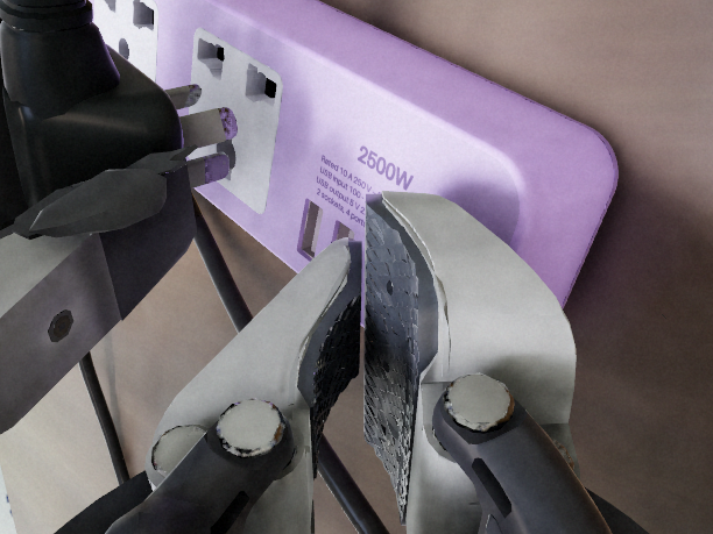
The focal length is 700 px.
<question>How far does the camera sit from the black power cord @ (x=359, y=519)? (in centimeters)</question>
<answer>16.9 cm.</answer>
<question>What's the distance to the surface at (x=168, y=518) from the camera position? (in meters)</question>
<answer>0.069 m.</answer>
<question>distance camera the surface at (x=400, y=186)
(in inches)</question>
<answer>5.0 in.</answer>
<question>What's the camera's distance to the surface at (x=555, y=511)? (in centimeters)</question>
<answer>6.8 cm.</answer>
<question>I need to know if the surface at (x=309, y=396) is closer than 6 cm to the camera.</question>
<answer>Nope.</answer>
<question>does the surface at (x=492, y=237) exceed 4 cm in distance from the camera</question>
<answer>Yep.</answer>
